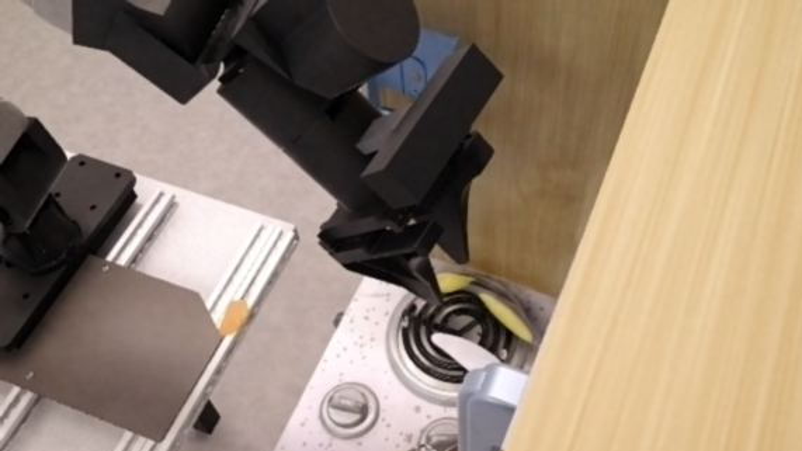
Does the stove knob at (343, 402) surpass 2.3 cm in width? (yes/no)
Answer: yes
Tell me the distance between the stove knob at (343, 402) and the knife at (461, 346). Measure in cm.
Answer: Just about 11.6 cm.
Guess how far the knife at (461, 346) is from the lens. Measure in cm.
Answer: 76.7 cm from the camera.
Tell me the distance from the viewpoint to the stove knob at (343, 402). Measure in cm.
Answer: The depth is 74.4 cm.
